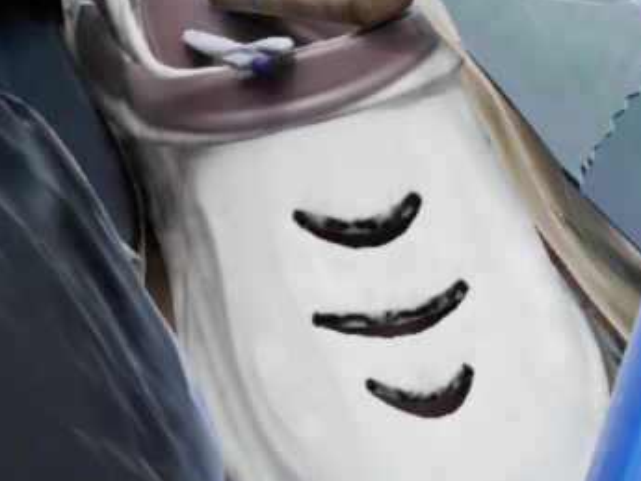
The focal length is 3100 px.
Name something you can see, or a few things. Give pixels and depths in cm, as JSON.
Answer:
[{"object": "toothbrush", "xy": [238, 58], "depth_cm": 90.6}]

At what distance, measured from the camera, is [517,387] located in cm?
88.7

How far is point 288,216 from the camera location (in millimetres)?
900

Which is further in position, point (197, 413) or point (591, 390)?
point (591, 390)

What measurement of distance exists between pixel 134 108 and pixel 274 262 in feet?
0.270

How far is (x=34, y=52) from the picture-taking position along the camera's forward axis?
1017 mm

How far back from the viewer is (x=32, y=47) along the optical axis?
3.342 feet

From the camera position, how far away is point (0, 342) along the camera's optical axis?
0.519 metres

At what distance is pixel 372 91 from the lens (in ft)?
2.979

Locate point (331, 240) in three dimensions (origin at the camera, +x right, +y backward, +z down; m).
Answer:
(0.003, -0.960, 0.000)

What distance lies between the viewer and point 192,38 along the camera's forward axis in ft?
3.291

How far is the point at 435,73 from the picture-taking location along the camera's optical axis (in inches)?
36.34

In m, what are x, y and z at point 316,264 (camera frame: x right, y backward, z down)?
(-0.001, -0.895, 0.007)

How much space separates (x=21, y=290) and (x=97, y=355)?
0.018 m

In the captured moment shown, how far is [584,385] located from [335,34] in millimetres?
174

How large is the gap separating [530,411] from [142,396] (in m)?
0.355
